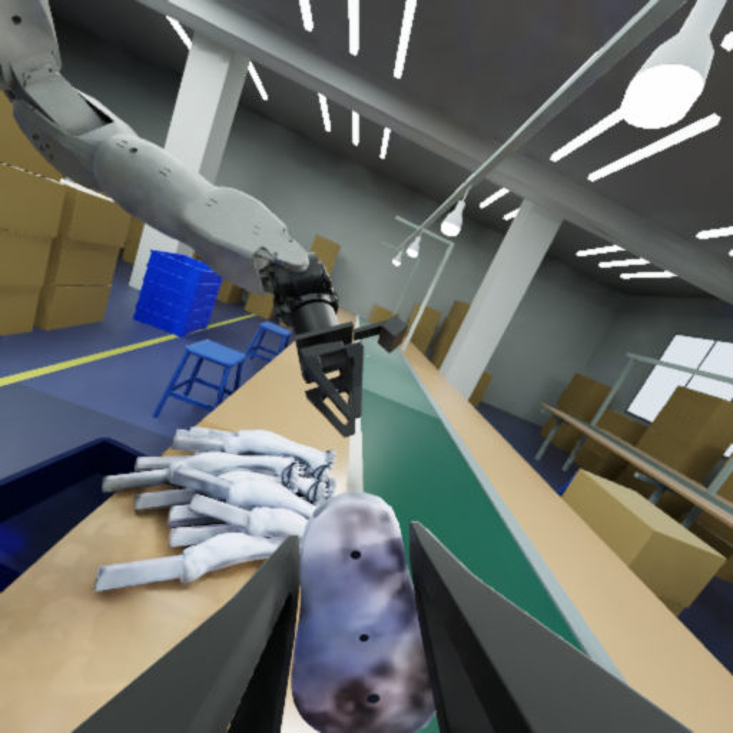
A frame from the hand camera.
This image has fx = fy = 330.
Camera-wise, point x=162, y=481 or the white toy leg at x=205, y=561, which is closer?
the white toy leg at x=205, y=561
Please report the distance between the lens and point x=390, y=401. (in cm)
151.4 centimeters
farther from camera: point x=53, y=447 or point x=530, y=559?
point x=53, y=447
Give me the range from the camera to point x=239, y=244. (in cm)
40.1 centimeters
